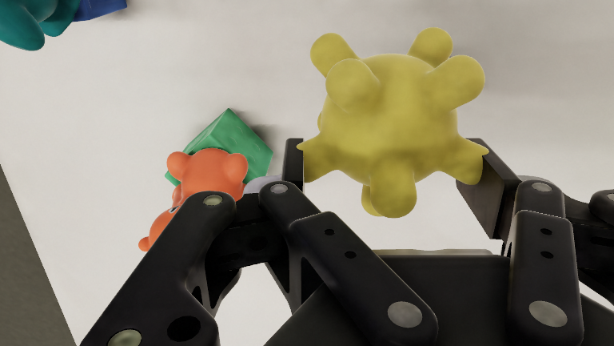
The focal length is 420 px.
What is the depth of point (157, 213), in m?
0.402
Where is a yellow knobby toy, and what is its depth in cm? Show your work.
Pixel: (393, 106)
Opposite edges: (387, 53), (396, 217)
Apparent span = √((396 - 387)² + (217 - 53)²) = 164 px
Physical span ≈ 5.5 cm
Depth = focal length · physical span / apparent span = 420 · 5.5 / 164 = 14.1 cm
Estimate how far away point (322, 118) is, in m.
0.152
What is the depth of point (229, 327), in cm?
47.4
